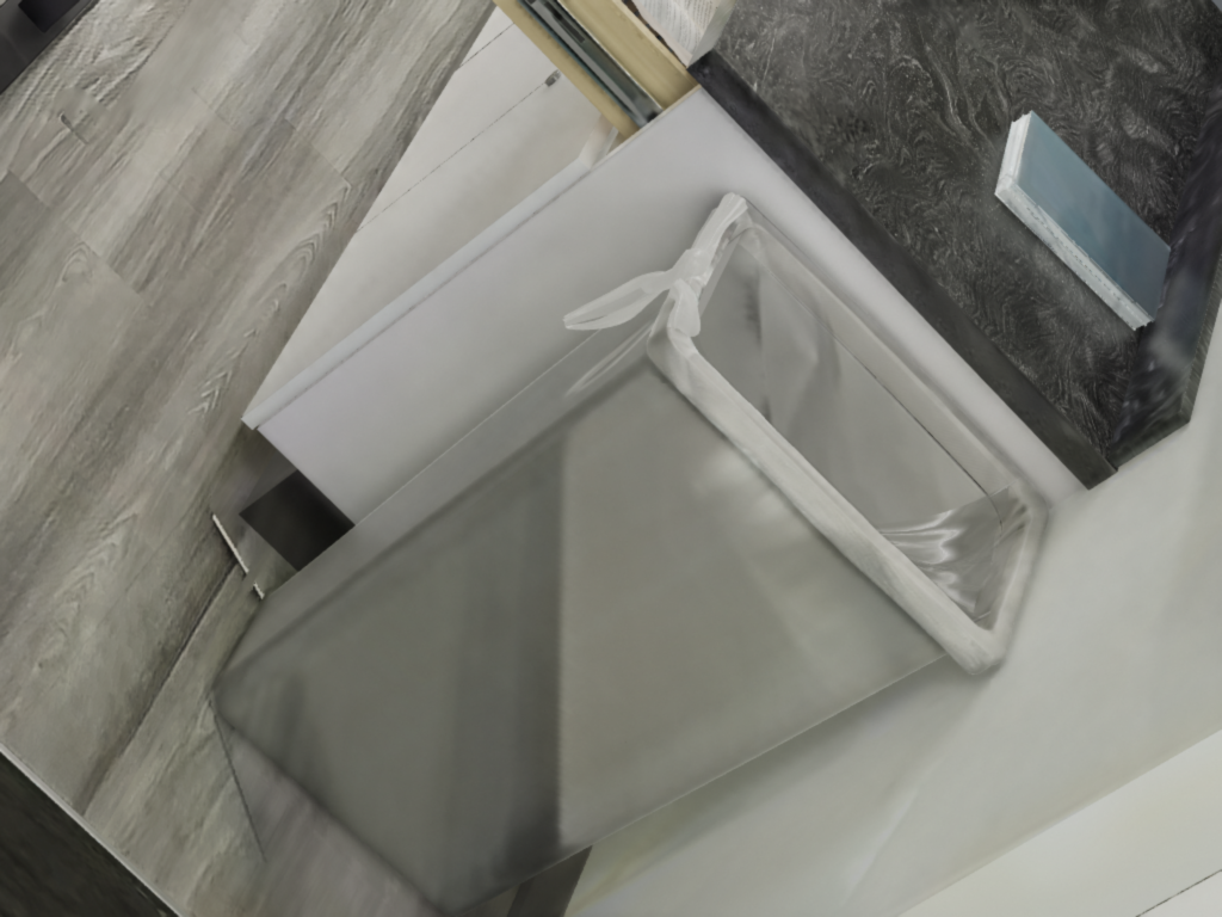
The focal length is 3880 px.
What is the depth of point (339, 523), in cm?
434.1
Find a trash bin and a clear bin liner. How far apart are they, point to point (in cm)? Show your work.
Trash bin: pixel (584, 604), depth ≈ 395.7 cm
Clear bin liner: pixel (829, 380), depth ≈ 402.3 cm
Difference across the image ≈ 34.3 cm
Depth difference = 402.3 - 395.7 = 6.6 cm
Total distance = √(difference across the image² + depth difference²) = √(34.3² + 6.6²) = 34.9 cm
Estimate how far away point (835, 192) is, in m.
3.916
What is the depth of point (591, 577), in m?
3.932
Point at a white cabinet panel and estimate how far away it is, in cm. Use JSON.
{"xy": [491, 167], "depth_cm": 429.9}
